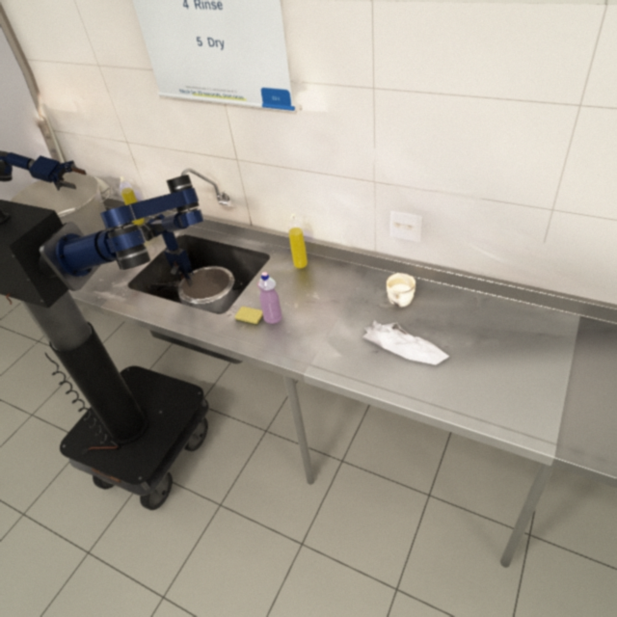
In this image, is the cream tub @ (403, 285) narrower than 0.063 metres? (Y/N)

N.

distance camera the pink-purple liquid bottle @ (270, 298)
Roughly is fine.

1.8 metres.

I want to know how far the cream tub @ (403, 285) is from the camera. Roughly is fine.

1.9 metres.

